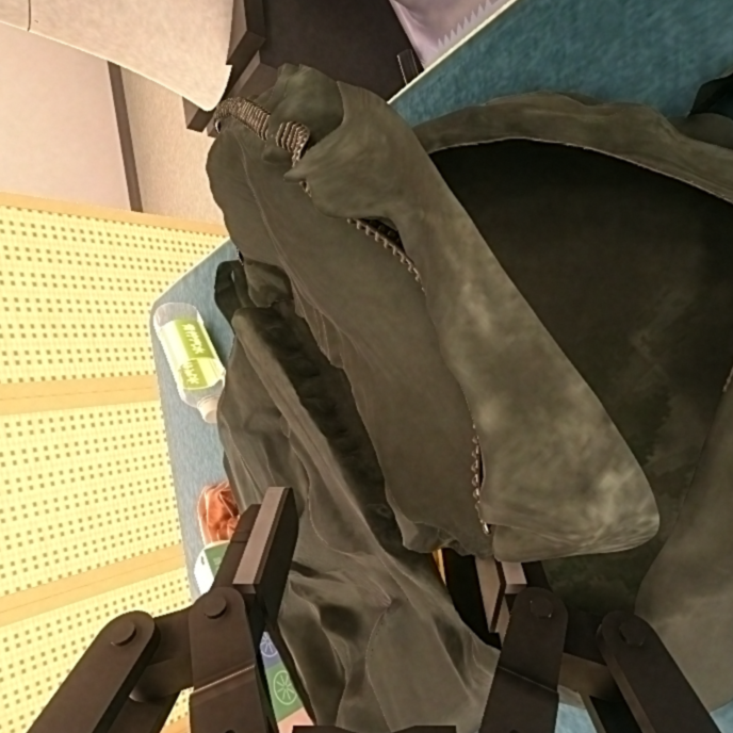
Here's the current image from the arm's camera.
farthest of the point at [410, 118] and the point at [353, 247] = the point at [410, 118]
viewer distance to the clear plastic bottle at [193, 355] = 53.3 cm
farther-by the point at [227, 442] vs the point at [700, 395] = 24.5 cm
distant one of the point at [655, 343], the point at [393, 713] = the point at [393, 713]
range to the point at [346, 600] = 30.3 cm
